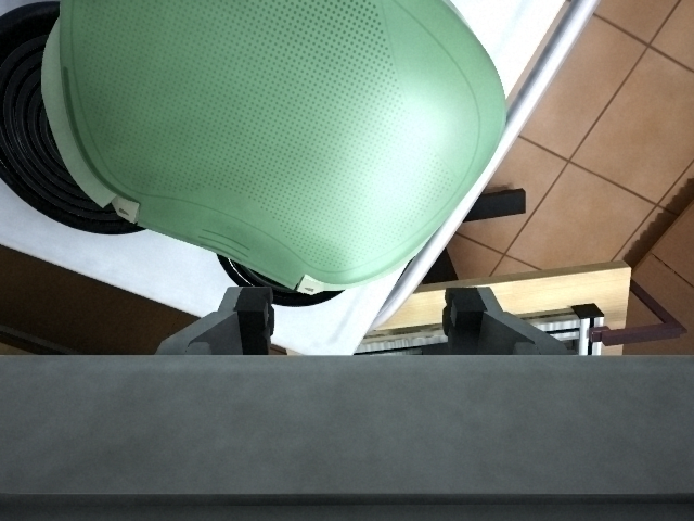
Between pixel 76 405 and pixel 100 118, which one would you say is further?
pixel 100 118

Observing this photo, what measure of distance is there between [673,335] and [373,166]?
2.348 feet

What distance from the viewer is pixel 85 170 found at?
0.970 feet

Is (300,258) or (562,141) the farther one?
(562,141)

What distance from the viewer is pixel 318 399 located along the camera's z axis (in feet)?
0.322

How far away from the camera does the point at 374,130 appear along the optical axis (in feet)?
0.928

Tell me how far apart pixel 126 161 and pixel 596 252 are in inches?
64.70

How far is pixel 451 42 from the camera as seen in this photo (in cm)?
27.6

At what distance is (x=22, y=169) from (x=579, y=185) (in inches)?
58.02

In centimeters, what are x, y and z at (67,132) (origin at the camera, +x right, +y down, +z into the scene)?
(-17.4, -7.9, 28.9)

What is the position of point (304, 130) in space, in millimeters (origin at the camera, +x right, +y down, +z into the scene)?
(-26, -78, 279)

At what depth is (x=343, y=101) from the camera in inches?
10.79

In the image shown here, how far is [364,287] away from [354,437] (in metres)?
0.513

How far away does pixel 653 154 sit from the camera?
1.437 metres

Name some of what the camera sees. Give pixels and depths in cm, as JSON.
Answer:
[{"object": "heating element", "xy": [15, 54], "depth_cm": 46.9}]

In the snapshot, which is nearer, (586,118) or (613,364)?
(613,364)

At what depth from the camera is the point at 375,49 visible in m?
0.267

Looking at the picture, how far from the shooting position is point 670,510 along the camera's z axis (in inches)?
3.13
